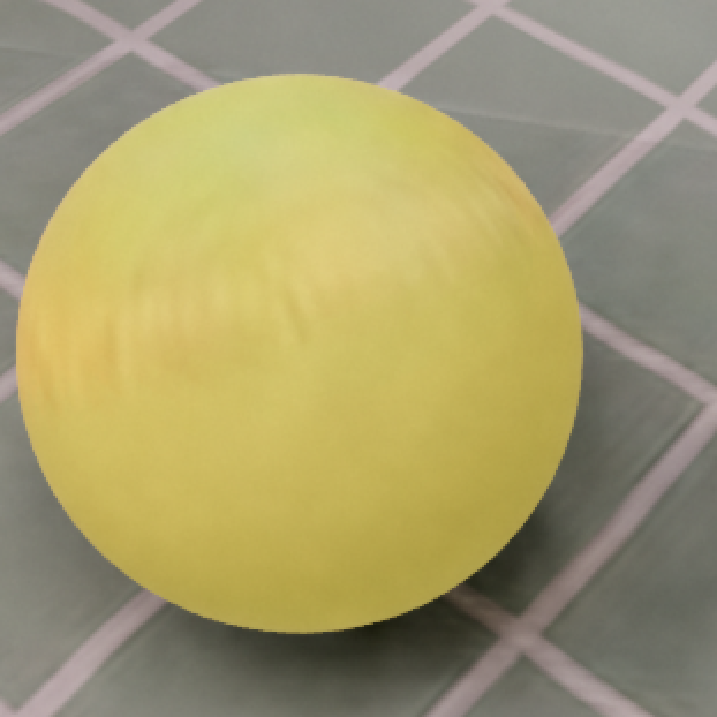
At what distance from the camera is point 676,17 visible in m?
0.272

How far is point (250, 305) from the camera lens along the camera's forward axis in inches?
6.10

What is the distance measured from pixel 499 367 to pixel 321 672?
55 mm

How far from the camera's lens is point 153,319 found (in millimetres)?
158

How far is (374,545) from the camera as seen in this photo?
162 mm

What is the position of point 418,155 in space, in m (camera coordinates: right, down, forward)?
(0.006, -0.021, 0.165)

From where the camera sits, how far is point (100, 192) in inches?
6.62

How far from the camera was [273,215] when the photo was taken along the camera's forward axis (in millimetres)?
157

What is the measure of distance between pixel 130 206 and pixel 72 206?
0.035 feet

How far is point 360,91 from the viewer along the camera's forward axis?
0.567ft

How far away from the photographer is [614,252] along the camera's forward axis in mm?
239

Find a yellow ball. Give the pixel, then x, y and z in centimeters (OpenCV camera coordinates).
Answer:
(250,323), at (-1.0, -0.3, 15.5)

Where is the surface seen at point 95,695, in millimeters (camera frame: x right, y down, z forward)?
(-31, 40, 196)

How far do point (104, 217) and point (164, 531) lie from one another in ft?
0.105
